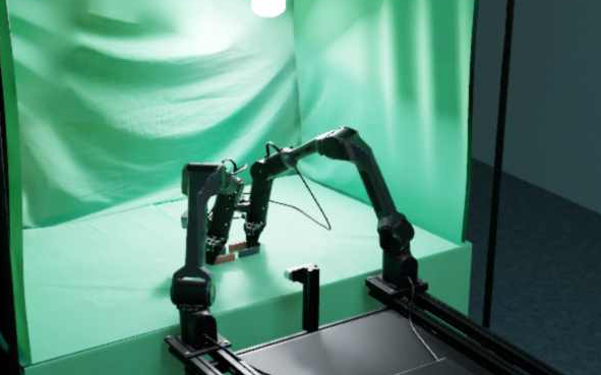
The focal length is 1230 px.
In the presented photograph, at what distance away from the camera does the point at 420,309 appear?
3.111 metres

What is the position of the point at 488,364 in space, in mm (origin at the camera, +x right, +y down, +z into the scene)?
(442, 416, 2886)

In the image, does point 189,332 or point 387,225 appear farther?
point 387,225

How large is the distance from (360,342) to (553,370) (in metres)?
0.468

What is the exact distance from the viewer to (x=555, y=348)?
14.554ft

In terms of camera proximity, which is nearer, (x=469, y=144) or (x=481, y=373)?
(x=481, y=373)

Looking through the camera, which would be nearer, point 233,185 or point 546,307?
point 233,185

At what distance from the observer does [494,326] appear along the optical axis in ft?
15.041

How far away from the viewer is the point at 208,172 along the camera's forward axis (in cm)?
291.4

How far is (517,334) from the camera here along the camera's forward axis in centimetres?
452.7

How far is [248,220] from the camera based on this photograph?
3338 mm

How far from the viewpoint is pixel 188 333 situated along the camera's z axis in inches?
113.51

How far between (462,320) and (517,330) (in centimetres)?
156.6

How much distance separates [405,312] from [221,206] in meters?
0.549

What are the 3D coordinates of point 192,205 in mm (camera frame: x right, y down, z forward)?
(-253, 43, 2881)

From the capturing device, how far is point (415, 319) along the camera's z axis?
310.1 centimetres

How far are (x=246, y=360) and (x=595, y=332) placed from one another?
205.0cm
